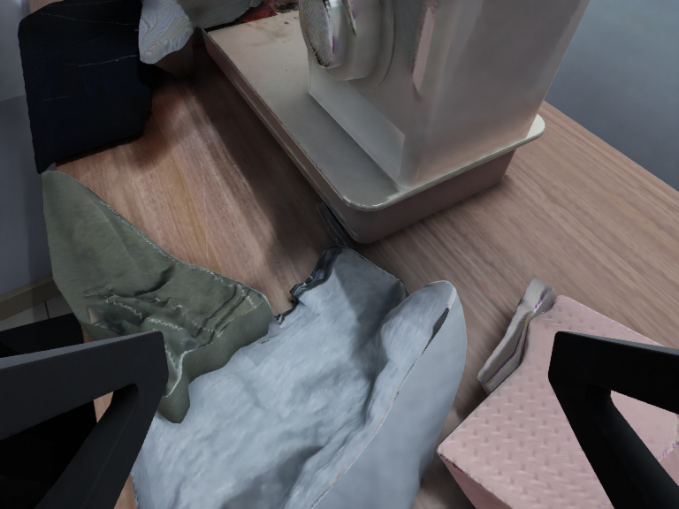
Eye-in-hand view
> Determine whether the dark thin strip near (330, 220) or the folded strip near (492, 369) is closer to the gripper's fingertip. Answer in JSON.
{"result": "folded strip"}
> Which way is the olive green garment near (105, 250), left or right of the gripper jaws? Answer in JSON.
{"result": "left"}
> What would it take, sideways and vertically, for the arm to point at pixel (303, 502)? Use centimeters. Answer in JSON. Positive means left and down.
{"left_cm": 2.1, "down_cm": 10.2}
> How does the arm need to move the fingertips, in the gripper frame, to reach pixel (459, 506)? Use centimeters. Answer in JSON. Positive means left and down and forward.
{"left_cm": -5.6, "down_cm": 12.7, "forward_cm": 6.3}
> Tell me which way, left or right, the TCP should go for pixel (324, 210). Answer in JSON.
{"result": "left"}
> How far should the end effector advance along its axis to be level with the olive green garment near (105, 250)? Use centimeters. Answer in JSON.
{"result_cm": 17.0}
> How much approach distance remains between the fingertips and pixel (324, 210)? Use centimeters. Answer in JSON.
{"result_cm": 22.0}
